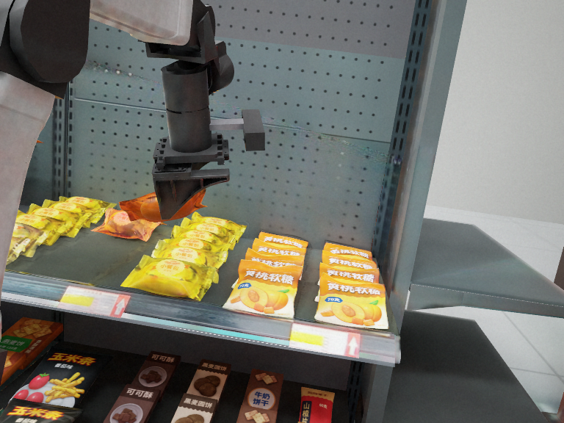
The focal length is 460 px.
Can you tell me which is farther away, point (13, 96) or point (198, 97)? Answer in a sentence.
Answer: Point (198, 97) is deeper.
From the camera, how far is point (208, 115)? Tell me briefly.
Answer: 60.4 centimeters or so.
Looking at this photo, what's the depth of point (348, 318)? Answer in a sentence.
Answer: It's about 64.7 centimeters away.
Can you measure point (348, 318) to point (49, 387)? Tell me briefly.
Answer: Looks like 58.9 centimeters.
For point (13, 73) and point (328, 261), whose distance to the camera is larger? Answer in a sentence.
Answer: It would be point (328, 261).
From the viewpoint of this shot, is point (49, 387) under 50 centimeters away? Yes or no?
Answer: no
